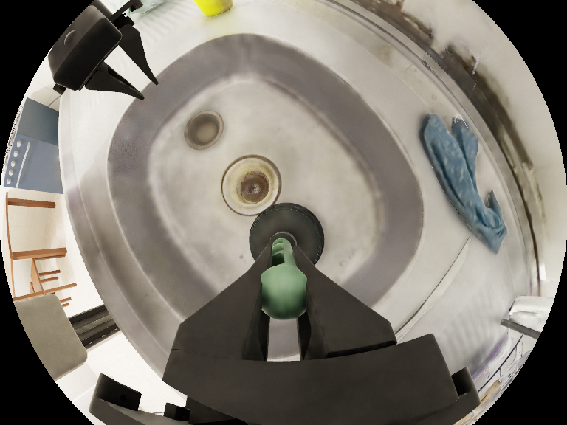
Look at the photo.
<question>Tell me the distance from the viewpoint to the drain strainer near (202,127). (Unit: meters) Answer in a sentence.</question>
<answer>The distance from the camera to the drain strainer near (202,127) is 0.286 m.</answer>
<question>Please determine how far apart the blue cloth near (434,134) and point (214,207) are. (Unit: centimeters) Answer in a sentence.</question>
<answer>The segment joining the blue cloth near (434,134) and point (214,207) has a length of 30.6 cm.</answer>
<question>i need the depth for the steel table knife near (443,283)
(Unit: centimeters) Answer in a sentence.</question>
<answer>The z-distance from the camera to the steel table knife near (443,283) is 15.4 cm.</answer>
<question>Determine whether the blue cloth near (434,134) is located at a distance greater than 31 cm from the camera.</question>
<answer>nope</answer>
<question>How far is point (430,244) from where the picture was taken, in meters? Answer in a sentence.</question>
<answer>Looking through the camera, point (430,244) is about 0.159 m away.</answer>
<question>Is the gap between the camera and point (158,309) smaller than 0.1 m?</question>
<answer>nope</answer>
